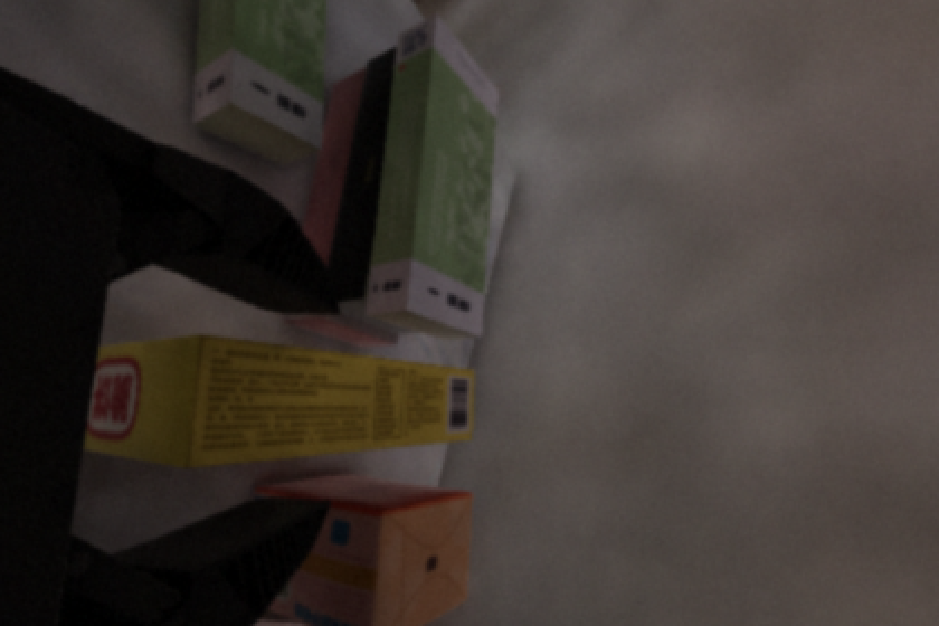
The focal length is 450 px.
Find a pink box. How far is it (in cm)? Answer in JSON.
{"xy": [320, 209], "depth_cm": 29.6}
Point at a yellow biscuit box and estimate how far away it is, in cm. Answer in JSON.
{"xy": [354, 401], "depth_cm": 19.3}
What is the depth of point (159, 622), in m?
0.094
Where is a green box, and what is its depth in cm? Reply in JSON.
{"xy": [260, 39], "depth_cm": 24.3}
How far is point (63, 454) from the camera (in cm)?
6.3
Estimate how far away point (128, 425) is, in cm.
15.9
